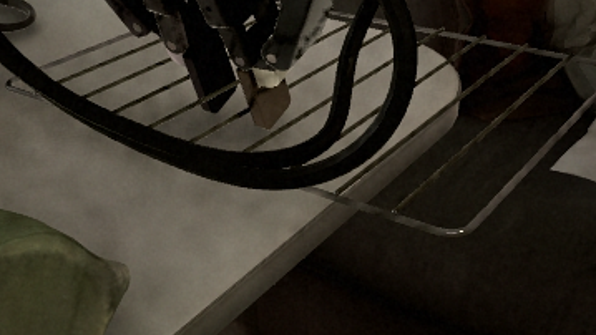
I'm trying to tell which is farther from the camera, the point at (452, 301) or the point at (216, 176). Tell me briefly. The more distant is the point at (452, 301).
How far is the black power cord at pixel (10, 0) from where the picture was taken? Tell me briefly. I'd say 541 millimetres.
depth check: the oven wire rack at pixel (422, 228) vs the point at (381, 52), which is farther
Tell me briefly. The point at (381, 52), it's more distant.
How much distance lies between the oven wire rack at pixel (422, 228) and the black power cord at pixel (10, 0), point to point? Tell me briefly. Around 354 millimetres, point to point.
Work out how far the point at (566, 100) is from the camera's viewpoint. Tell me briefly. Looks like 1223 millimetres.
